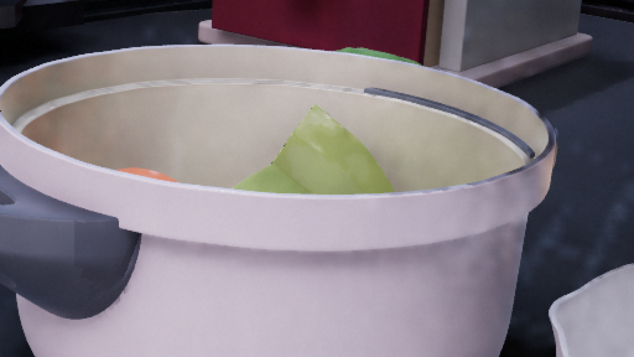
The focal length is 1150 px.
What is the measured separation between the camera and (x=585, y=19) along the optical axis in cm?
71.0

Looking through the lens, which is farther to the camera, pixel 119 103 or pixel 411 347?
pixel 119 103

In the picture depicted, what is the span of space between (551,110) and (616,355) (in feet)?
0.86

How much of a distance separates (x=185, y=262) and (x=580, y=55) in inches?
16.99

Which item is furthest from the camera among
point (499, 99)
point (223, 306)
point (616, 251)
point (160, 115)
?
point (616, 251)

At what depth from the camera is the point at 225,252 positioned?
0.641ft

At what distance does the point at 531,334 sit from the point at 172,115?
10.4 centimetres

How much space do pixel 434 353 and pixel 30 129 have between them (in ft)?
0.33

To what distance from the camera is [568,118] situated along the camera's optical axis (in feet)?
1.56

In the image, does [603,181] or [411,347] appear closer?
[411,347]

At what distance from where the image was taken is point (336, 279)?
0.650 ft

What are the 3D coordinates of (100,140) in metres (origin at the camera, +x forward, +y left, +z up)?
(0.279, 0.052, 0.009)

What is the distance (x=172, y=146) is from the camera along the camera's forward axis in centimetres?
29.4

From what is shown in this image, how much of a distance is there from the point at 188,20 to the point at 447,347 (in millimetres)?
422

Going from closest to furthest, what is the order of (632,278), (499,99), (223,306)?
1. (223,306)
2. (632,278)
3. (499,99)

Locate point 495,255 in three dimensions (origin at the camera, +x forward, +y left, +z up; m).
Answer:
(0.219, -0.034, -0.015)

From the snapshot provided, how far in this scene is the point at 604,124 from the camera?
0.47m

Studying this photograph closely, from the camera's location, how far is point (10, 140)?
21.1 centimetres

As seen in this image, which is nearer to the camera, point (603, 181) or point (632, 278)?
point (632, 278)

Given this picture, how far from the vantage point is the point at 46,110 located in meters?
0.26

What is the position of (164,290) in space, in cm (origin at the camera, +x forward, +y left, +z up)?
(20.0, 2.7, -2.0)

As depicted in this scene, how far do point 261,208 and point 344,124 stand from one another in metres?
0.11

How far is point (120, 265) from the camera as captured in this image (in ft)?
0.65
